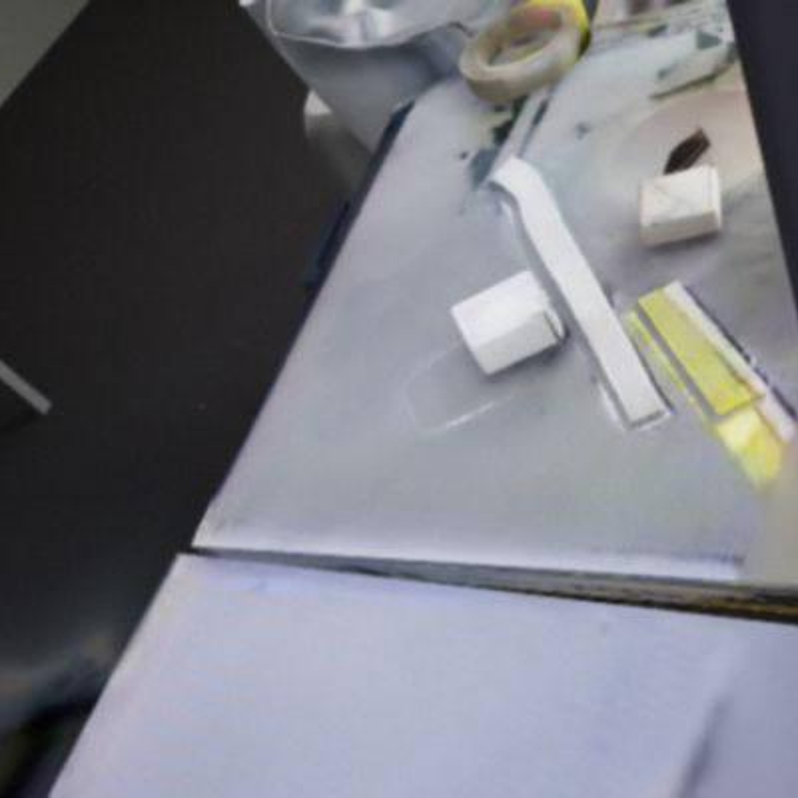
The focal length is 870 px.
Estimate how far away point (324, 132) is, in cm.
112.5
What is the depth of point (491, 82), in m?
0.745
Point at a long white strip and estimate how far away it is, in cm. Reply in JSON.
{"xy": [535, 208], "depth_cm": 63.2}
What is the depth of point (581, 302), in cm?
55.2
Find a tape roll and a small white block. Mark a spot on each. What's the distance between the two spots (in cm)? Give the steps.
Tape roll: at (563, 12), depth ~ 75.4 cm
Small white block: at (683, 210), depth ~ 54.0 cm
Gap in the image plane ~ 21.8 cm
Depth gap = 75.4 - 54.0 = 21.4 cm
Distance = sqrt(gap in the image plane**2 + depth gap**2) = sqrt(21.8**2 + 21.4**2) = 30.5 cm
